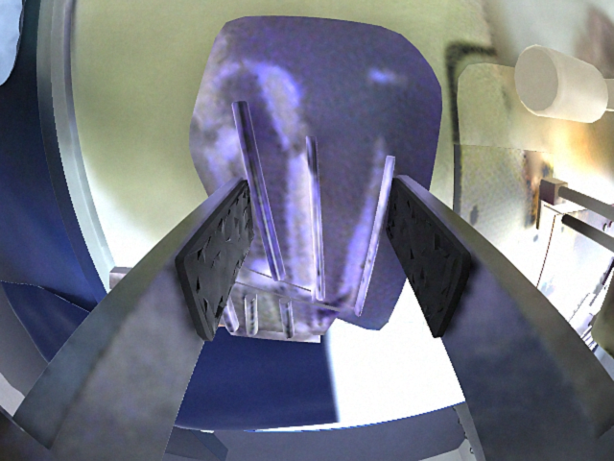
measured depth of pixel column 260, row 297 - 108 millimetres
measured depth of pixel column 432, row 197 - 67 millimetres
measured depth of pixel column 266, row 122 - 84 millimetres
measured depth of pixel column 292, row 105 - 82 millimetres
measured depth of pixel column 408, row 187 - 77 millimetres
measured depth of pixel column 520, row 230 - 146 millimetres
